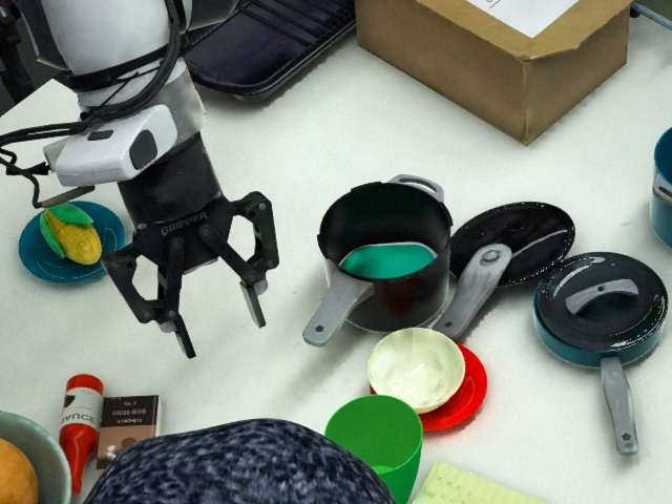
Query: Depth to the toy corn @ column 83, row 246, please. In feet, please. Leave out the unit.
Result: 5.0
Query: distance from camera to the small white dish @ column 422, row 366 in feet? Leave out the unit.
Result: 4.7
Query: Which is closer to the camera if you compare the teal frying pan @ column 614, row 380 and the point at column 122, row 161?
Result: point at column 122, row 161
